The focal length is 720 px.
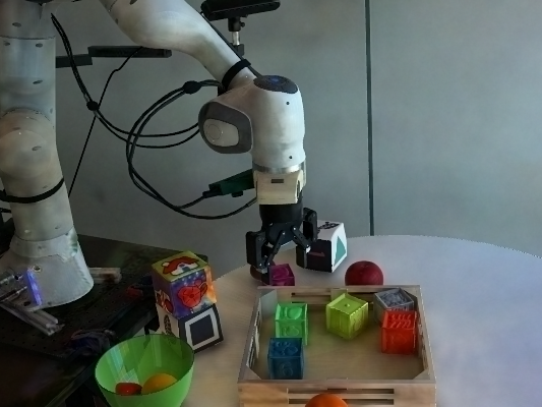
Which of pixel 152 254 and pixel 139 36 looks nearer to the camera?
pixel 139 36

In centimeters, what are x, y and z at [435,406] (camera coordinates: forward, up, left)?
(108.6, -30.6, -24.9)

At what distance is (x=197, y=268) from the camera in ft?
4.016

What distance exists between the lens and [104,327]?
141.3 centimetres

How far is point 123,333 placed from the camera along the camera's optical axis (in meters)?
1.408

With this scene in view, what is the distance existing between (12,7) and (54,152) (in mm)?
259

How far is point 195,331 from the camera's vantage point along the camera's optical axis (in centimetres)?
125.1

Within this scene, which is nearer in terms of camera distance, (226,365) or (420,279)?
(226,365)

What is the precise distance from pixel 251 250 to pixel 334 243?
1.007ft

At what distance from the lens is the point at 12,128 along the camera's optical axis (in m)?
1.270

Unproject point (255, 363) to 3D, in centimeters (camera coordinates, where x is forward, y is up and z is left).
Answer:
(122.2, -27.1, 2.6)

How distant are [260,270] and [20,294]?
1.822ft

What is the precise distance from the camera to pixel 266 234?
47.56 inches

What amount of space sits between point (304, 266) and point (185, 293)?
220 millimetres

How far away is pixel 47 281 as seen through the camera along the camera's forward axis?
56.45 inches

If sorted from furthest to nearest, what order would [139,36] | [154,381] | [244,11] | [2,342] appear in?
[244,11]
[2,342]
[139,36]
[154,381]

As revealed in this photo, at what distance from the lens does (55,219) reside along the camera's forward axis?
4.607 ft

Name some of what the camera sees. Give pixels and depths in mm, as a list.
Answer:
- lime green block (346, 322): 1257 mm
- red block (403, 331): 1199 mm
